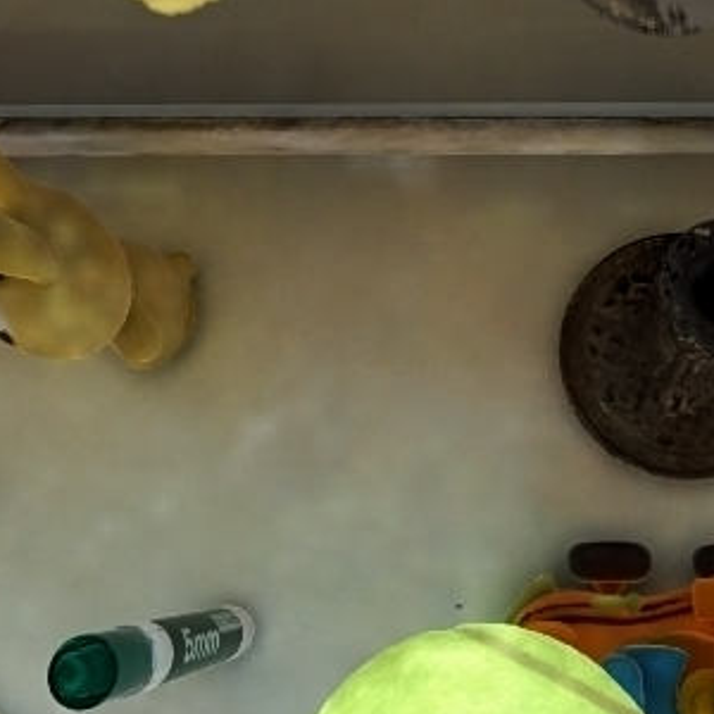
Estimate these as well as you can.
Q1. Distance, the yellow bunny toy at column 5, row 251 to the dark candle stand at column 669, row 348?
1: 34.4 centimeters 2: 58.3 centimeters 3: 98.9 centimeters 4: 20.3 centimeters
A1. 4

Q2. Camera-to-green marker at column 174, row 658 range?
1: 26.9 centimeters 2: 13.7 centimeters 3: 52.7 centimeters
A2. 1

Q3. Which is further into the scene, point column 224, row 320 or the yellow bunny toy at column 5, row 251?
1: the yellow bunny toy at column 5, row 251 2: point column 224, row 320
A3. 2

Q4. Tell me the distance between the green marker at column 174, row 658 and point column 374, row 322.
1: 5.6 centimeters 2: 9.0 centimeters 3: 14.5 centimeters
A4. 3

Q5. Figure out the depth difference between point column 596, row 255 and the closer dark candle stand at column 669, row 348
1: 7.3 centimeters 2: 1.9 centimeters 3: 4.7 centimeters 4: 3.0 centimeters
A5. 3

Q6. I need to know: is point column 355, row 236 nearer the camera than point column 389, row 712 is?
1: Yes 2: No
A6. 2

